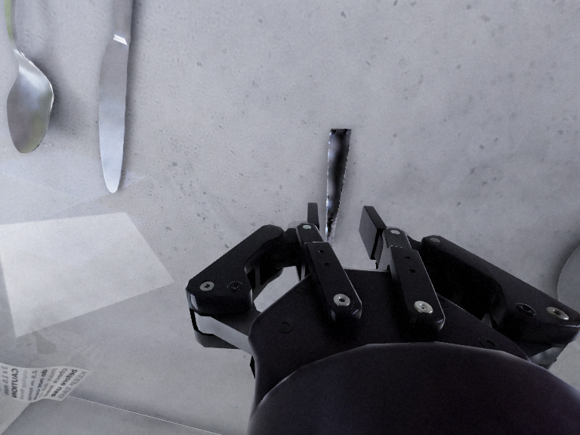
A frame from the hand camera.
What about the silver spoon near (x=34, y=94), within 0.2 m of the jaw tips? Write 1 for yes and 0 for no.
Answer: 0
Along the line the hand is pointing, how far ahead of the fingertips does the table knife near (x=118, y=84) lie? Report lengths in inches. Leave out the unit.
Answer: 1.0
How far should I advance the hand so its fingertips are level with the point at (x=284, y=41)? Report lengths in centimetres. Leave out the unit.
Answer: 3.1
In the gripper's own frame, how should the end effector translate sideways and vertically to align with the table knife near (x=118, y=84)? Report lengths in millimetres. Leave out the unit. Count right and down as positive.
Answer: [-163, -89]
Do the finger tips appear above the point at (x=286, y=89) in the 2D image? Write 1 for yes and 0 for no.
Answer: 0
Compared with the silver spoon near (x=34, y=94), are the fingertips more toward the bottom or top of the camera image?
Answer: bottom
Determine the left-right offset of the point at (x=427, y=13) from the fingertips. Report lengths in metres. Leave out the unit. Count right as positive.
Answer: 0.048
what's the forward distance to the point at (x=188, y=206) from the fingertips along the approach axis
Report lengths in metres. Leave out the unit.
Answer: 0.030
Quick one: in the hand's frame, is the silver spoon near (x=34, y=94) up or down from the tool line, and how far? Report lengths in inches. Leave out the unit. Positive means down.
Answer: -3.3
